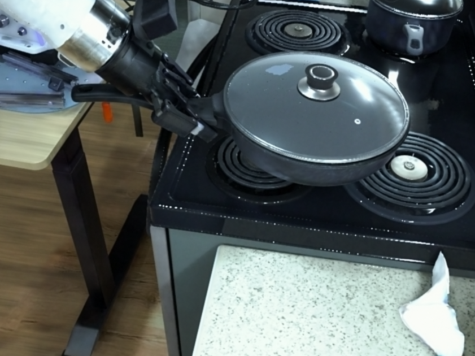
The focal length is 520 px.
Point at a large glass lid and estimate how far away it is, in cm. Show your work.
Position in the image: (296, 108)
Endpoints: (223, 91), (408, 122)
Apparent size = √((408 - 223)² + (122 - 91)²) = 188 px
True size ≈ 26.4 cm
Distance from the camera = focal length × true size / apparent size = 520 × 26.4 / 188 = 73.0 cm
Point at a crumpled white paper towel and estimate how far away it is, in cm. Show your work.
Position in the image: (419, 320)
Endpoints: (405, 323), (455, 311)
Apparent size = √((455 - 405)² + (323 - 311)²) = 51 px
True size ≈ 7.1 cm
Distance from the camera = focal length × true size / apparent size = 520 × 7.1 / 51 = 72.4 cm
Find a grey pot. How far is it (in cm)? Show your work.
Position in the image: (392, 35)
Endpoints: (366, 17), (450, 34)
Apparent size = √((450 - 366)² + (34 - 17)²) = 86 px
True size ≈ 17.8 cm
Distance from the camera = focal length × true size / apparent size = 520 × 17.8 / 86 = 107.6 cm
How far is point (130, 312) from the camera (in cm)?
170.1
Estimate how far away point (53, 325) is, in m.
1.647
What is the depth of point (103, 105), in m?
1.297
